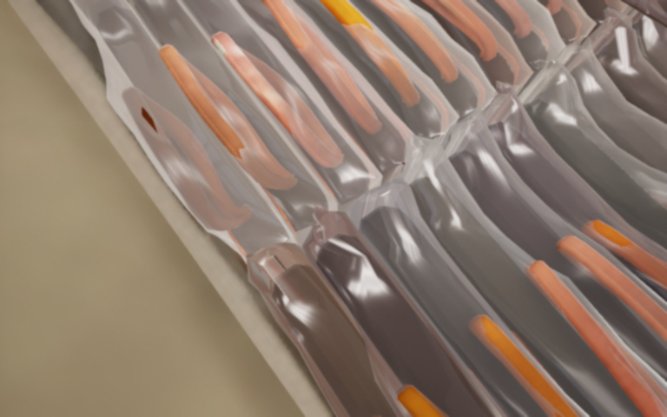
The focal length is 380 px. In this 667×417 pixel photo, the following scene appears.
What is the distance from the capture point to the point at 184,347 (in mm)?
66

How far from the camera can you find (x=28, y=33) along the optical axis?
0.291 ft

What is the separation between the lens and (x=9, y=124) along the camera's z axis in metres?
0.075

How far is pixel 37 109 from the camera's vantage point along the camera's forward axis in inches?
3.11

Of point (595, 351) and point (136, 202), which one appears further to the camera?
point (595, 351)

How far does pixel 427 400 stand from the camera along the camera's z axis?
11.3 cm

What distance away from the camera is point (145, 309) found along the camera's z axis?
6.7cm

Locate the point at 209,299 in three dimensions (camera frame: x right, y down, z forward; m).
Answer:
(-0.024, 0.017, 0.072)

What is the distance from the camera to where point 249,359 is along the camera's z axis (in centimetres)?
6.9

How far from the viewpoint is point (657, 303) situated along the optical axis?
11.5cm

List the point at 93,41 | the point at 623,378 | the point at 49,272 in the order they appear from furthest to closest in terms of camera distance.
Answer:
the point at 93,41 > the point at 623,378 > the point at 49,272

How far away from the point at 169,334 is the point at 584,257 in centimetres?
12.5

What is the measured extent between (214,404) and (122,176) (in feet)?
0.160

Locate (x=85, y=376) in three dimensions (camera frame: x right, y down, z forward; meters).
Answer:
(-0.038, 0.026, 0.058)

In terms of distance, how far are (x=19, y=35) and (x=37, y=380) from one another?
7.8 cm

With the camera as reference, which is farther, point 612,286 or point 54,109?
point 612,286

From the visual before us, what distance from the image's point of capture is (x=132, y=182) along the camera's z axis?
0.259 feet

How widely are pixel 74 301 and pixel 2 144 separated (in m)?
0.035

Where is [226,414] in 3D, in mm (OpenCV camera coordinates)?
(-18, 34, 63)

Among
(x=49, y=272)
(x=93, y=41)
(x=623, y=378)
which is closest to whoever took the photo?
(x=49, y=272)

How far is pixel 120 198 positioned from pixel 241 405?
0.151 feet

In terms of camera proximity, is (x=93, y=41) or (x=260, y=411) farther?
(x=93, y=41)
